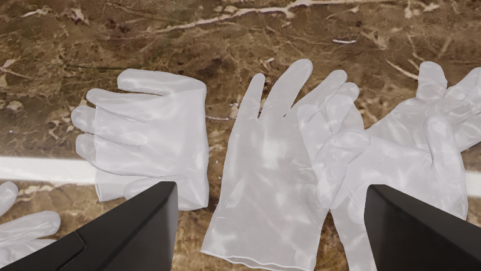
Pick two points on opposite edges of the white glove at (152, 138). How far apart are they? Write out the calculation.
True span: about 12.3 cm
Opposite edges: (75, 140), (207, 138)
Span in pixels = sqrt((207 - 75)^2 + (140 - 138)^2) = 132 px
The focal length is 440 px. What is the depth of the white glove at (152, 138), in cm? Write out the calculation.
Depth = focal length * true span / span in pixels = 440 * 12.3 / 132 = 41.0 cm
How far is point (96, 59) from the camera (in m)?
0.479
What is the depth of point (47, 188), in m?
0.411
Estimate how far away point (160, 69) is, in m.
0.474
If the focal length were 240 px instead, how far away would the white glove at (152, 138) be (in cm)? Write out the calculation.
Depth = focal length * true span / span in pixels = 240 * 12.3 / 132 = 22.4 cm
